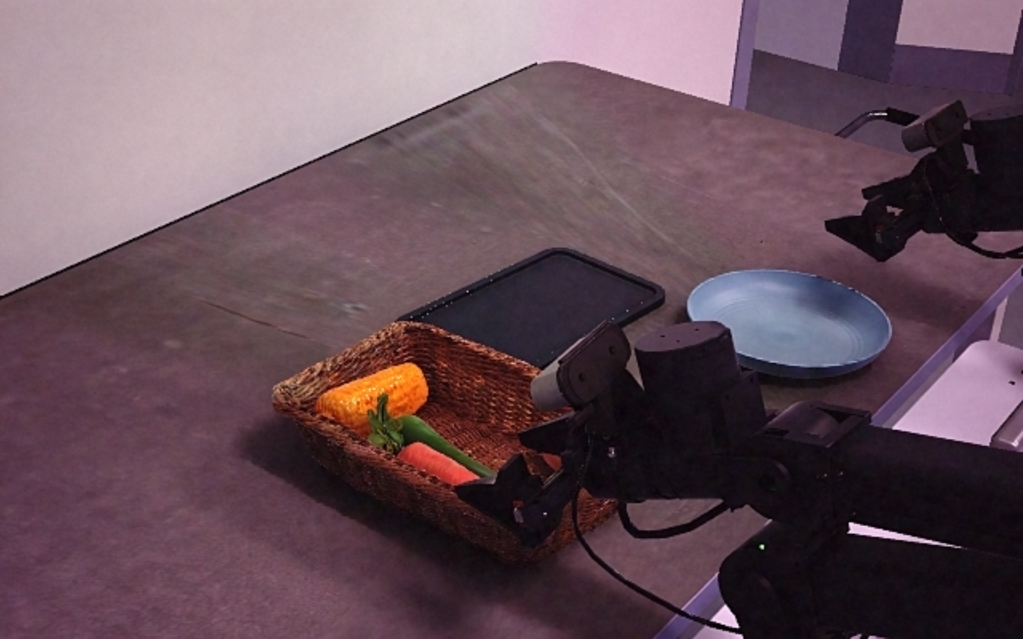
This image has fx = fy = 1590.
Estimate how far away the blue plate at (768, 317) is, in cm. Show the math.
Physical size ≈ 20.0 cm
Edges: (687, 309), (890, 338)
Apparent size = √((890 − 687)² + (338 − 309)²) = 205 px
Depth = focal length × physical size ÷ apparent size = 1590 × 20.0 ÷ 205 = 155.1 cm
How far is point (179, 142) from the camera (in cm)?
172.3
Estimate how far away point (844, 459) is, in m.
0.97
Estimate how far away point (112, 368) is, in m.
1.47
